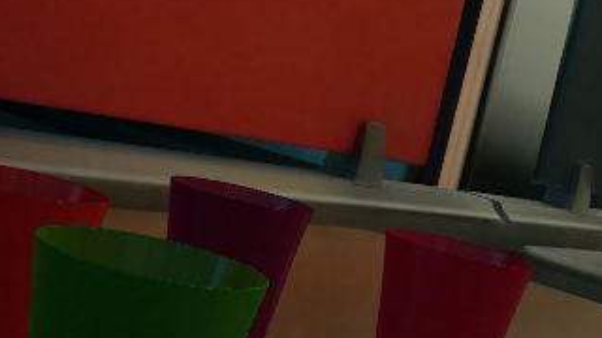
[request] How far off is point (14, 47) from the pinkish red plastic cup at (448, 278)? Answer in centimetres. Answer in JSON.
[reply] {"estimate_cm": 55}
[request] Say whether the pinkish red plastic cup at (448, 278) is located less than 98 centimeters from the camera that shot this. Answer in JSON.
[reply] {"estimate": true}
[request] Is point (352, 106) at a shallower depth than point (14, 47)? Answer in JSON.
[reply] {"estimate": false}
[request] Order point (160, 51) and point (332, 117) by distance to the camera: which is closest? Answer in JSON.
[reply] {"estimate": "point (160, 51)"}
